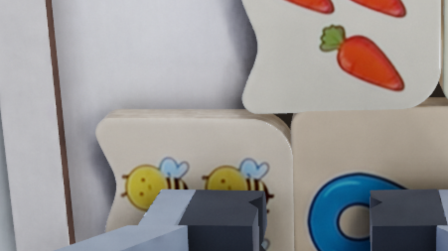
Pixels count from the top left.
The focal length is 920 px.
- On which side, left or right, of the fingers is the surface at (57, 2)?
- Left.
